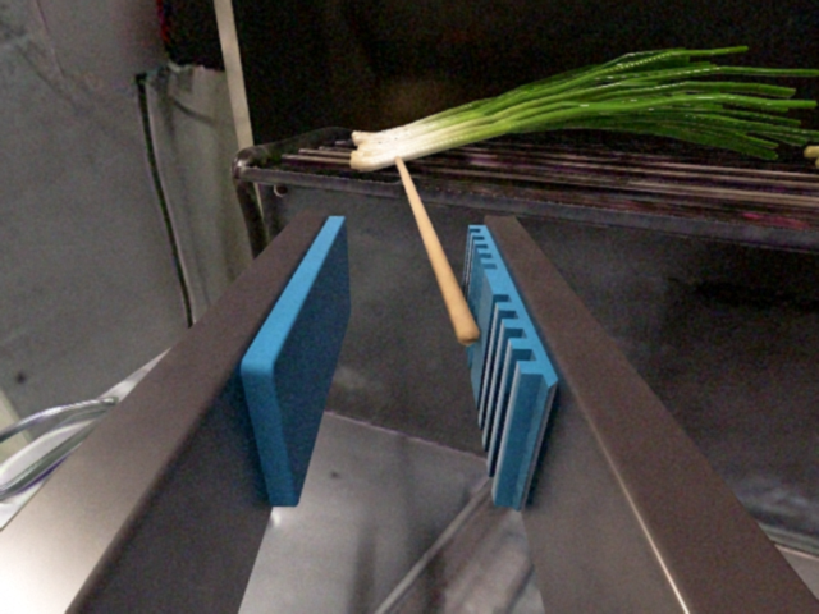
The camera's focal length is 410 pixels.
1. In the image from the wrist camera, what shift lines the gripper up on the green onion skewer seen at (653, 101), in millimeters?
90 millimetres to the right, 26 millimetres up
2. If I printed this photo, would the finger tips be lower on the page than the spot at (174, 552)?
no
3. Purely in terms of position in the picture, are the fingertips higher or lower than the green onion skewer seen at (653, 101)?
lower
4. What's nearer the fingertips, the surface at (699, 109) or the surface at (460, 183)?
the surface at (699, 109)
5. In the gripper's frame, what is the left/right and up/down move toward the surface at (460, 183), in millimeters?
45 millimetres to the right, 56 millimetres down
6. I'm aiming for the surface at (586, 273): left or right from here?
right
